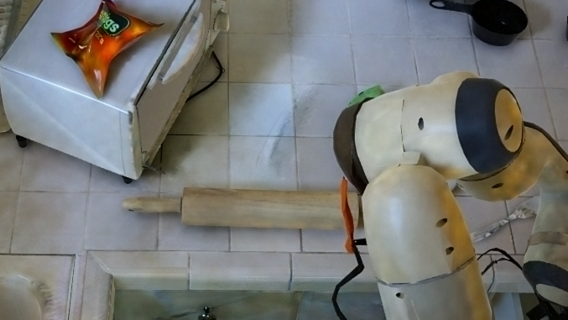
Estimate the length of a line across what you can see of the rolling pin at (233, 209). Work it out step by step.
Actual span ≈ 5.8 cm
Edges: (233, 226), (234, 189)
Apparent span = √((234 - 233)² + (226 - 189)²) = 37 px
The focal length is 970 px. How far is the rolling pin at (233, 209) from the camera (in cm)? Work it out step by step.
Distance = focal length × actual span / apparent span = 970 × 5.8 / 37 = 152.1 cm
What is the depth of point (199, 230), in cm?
152.0
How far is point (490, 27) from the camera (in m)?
1.798
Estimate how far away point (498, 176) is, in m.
1.172
